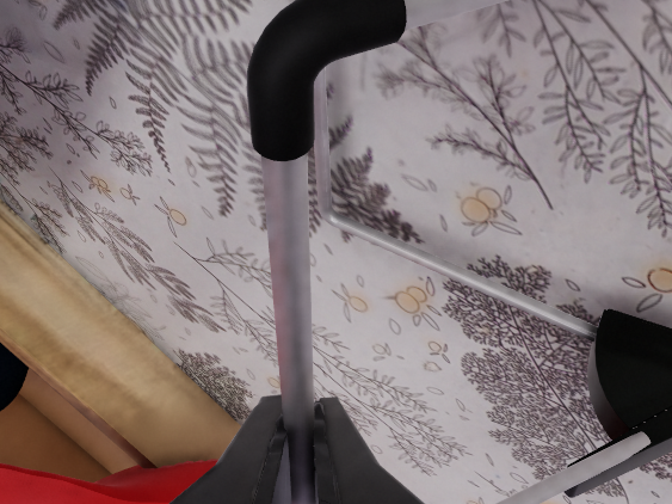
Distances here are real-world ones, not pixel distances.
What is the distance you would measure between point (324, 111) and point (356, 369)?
0.150 metres

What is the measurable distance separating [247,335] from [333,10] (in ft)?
1.029

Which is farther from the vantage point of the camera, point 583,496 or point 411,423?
point 411,423

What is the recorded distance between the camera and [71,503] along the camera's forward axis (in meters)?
0.333

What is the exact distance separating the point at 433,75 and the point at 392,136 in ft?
0.093

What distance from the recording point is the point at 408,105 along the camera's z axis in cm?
24.1

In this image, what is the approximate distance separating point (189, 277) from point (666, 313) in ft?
0.689

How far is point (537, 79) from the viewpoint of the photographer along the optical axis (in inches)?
8.50

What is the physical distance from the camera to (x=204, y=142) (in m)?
0.295

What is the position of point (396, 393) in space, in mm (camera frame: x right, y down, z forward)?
(28, 64, 349)

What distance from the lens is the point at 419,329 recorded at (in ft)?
1.020

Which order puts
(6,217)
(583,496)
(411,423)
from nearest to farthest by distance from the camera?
(583,496), (411,423), (6,217)

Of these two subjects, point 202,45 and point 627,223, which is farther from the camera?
point 202,45

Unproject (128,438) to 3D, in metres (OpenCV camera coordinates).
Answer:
(-0.110, 0.099, 0.398)

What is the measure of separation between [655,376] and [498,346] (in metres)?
0.077

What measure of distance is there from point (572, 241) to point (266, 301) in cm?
14.9

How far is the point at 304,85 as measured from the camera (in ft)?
0.238

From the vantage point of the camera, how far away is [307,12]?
0.070m

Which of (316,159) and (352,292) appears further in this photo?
(352,292)

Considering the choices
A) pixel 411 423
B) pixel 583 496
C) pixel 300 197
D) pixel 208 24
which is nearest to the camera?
pixel 300 197

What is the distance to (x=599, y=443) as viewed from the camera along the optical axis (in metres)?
0.307

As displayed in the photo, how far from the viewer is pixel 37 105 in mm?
328

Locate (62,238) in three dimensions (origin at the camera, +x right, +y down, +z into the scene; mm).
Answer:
(-143, -7, 395)
